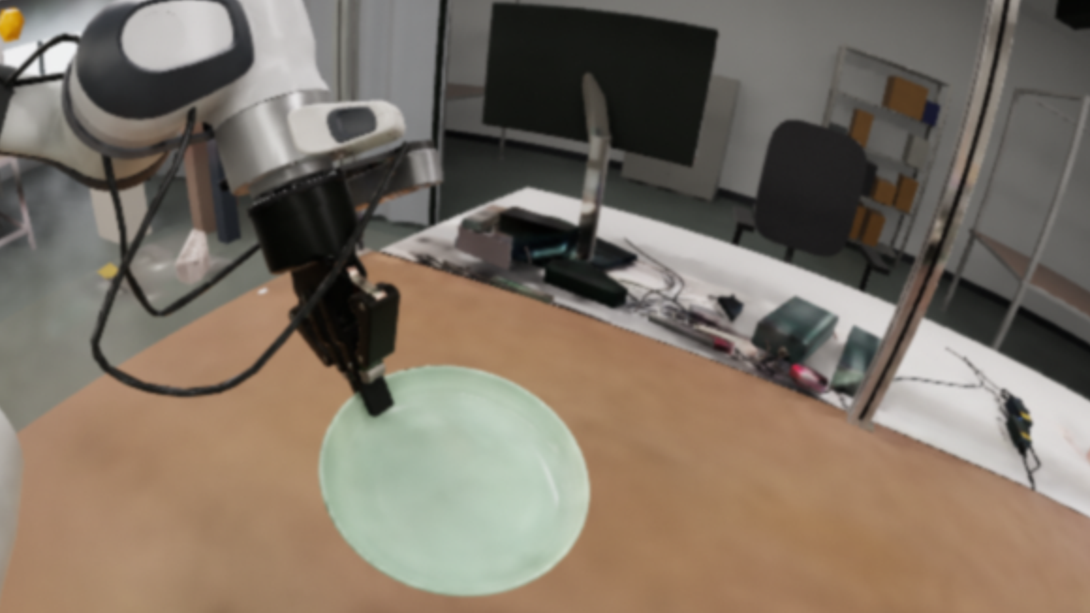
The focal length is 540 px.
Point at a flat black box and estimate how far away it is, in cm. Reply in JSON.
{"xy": [545, 228], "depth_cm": 117.0}
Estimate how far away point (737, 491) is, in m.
0.700
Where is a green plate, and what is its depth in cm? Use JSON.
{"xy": [425, 506], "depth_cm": 37.6}
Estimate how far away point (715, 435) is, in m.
0.794
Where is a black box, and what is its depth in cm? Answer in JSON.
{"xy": [587, 281], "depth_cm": 110.9}
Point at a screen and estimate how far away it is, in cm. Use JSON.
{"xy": [594, 83], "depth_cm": 104.9}
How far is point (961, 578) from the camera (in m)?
0.573
